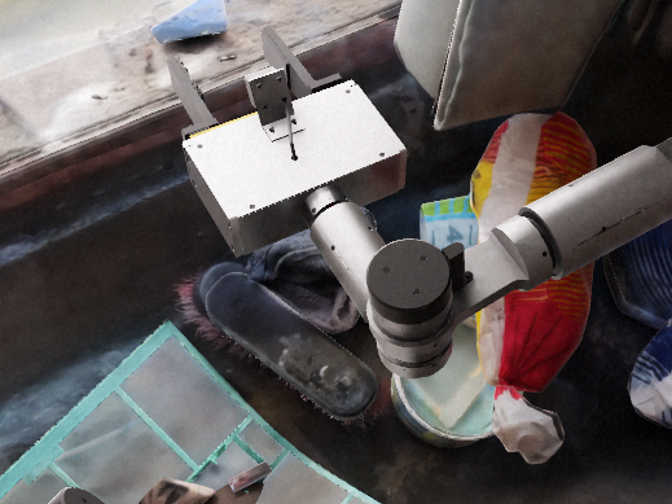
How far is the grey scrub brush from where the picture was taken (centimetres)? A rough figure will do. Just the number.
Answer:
85
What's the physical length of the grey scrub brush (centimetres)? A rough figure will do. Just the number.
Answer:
19
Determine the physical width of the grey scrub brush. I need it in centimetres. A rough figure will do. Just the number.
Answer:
6
